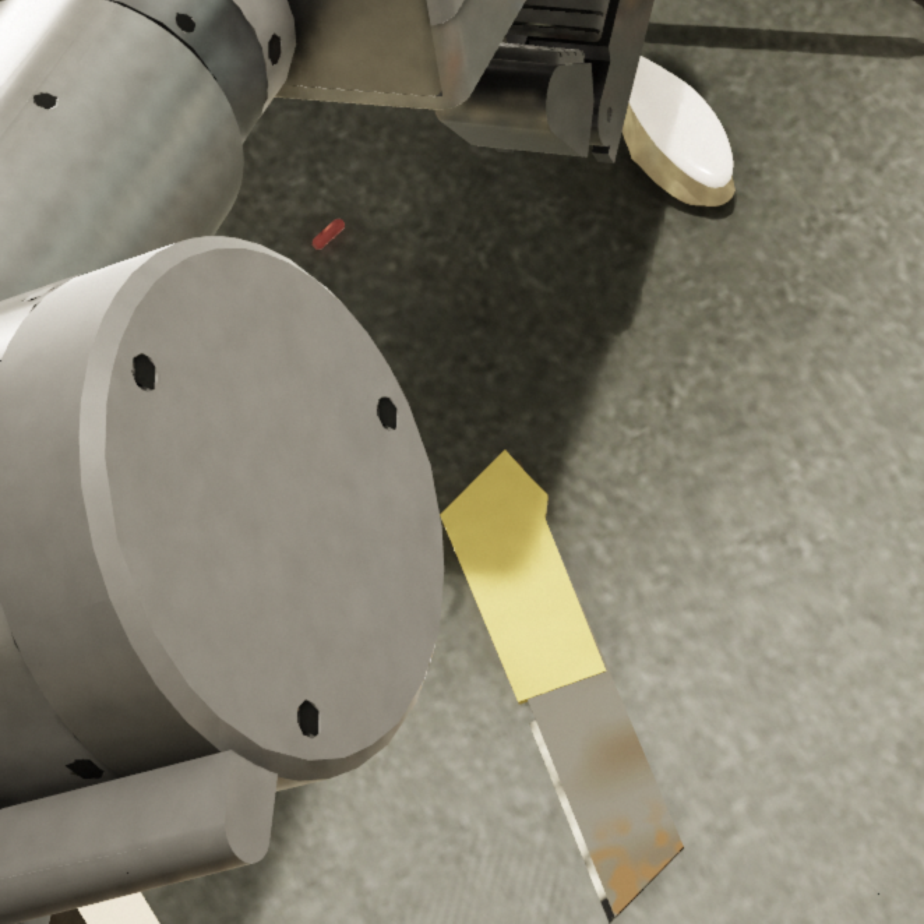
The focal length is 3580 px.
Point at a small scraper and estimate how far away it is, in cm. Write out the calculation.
Position in the image: (619, 789)
Edge pixels: (518, 702), (607, 665)
Size in the image = √((607 - 518)² + (702 - 665)²) = 96 px
Real size ≈ 1.8 cm
Distance = focal length × real size / size in the image = 3580 × 1.8 / 96 = 67.1 cm
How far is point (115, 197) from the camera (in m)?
0.53
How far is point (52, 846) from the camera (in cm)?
41.1
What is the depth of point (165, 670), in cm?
39.7
